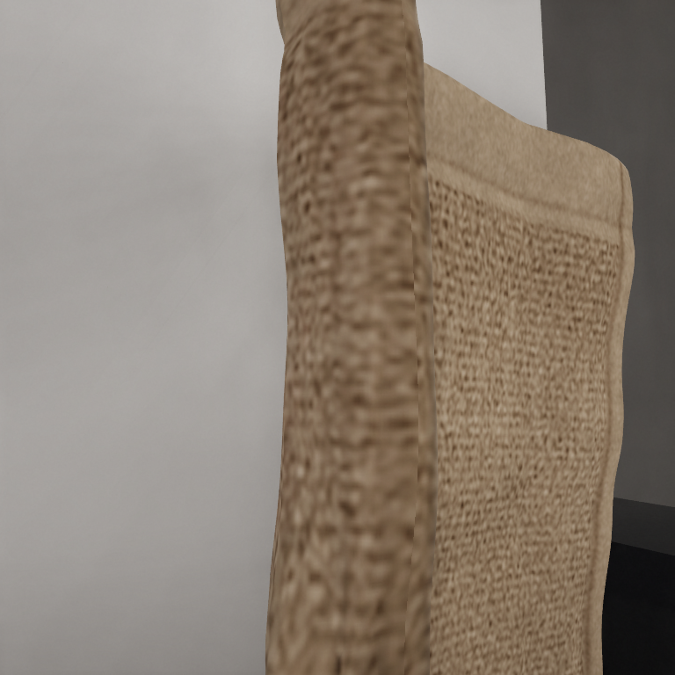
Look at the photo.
The spot at pixel (569,26) is how far from the camera (centimeters)? 151.9 cm
Tell me: the spot at pixel (456,512) or the spot at pixel (661,407), which is nearer the camera? The spot at pixel (456,512)
How much is the distance from the spot at pixel (456,512) to the spot at pixel (661,407) (centimeters)? 162.7 cm
From where the camera is, is the spot at pixel (439,82) the more distant one compared to the spot at pixel (606,141)? Reply YES or NO. NO
Let me know the depth of the spot at pixel (290,627). Give it in centimeters. 8.4 cm
From where this photo was taken, how far away is the spot at pixel (266,424) (centimeters)? 17.3 cm
